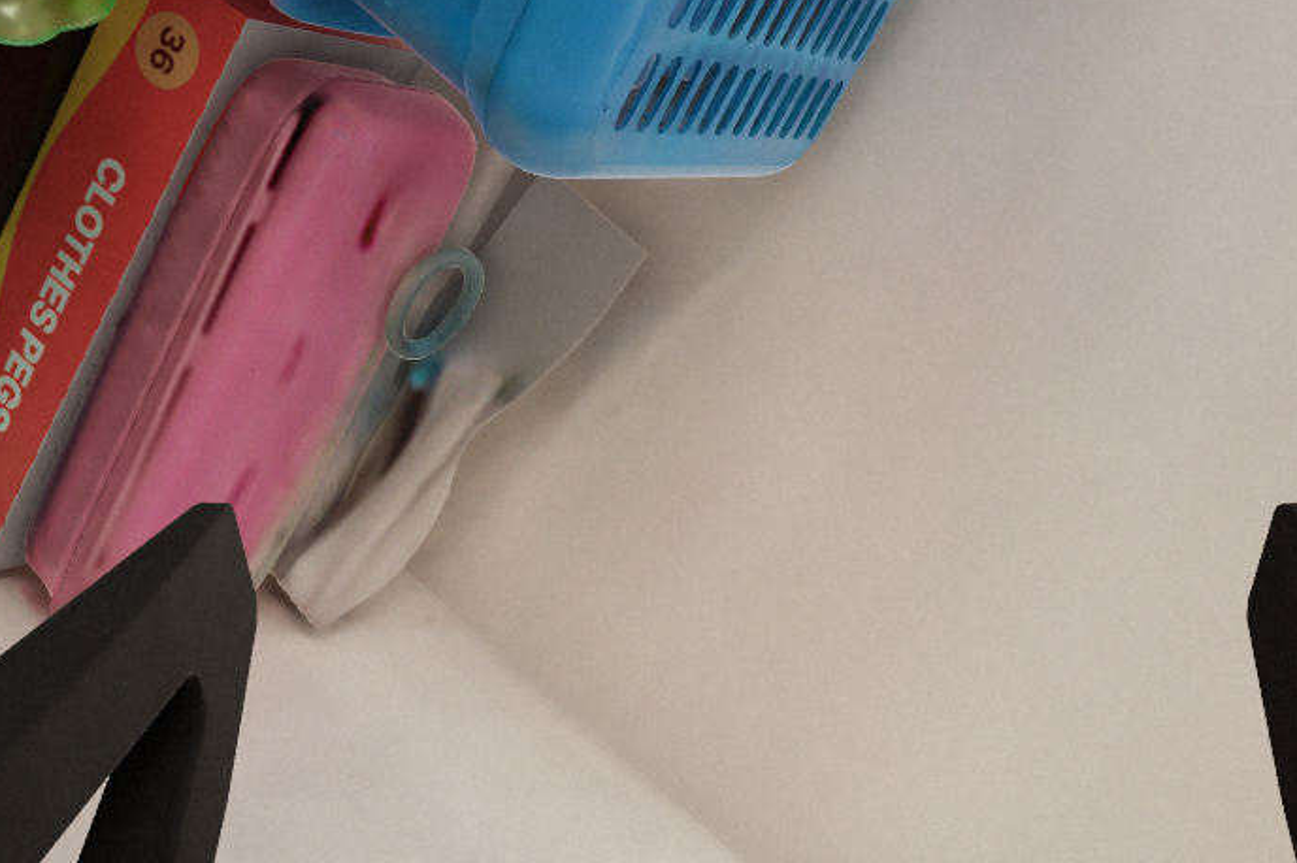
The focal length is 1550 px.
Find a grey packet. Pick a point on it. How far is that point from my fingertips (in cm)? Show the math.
Where the fingertips would meet: at (753, 554), depth ≈ 13.7 cm
Grey packet: at (492, 306), depth ≈ 47.1 cm
Forward = object depth - fingertip depth = 47.1 - 13.7 = 33.4 cm
Right of the fingertips ≈ -7.1 cm
Down from the fingertips ≈ -2.5 cm
Distance = sqrt(forward^2 + right^2 + down^2) = sqrt(33.4^2 + (-7.1)^2 + (-2.5)^2) = 34.2 cm
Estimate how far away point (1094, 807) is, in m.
0.46
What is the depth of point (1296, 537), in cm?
12.8
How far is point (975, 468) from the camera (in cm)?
45.8
